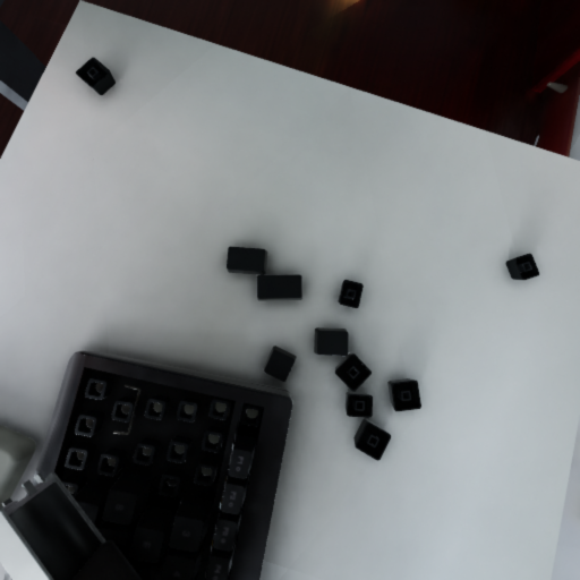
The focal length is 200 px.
<question>Distance of the surface at x=250, y=125 from the lens?</question>
<answer>149 mm</answer>
<question>Estimate the camera's range to the removed black keycap at x=279, y=291.</question>
<answer>132 mm</answer>
<question>Compute the depth of the black keyboard at x=156, y=466 in camera coordinates.</question>
<answer>123 mm</answer>
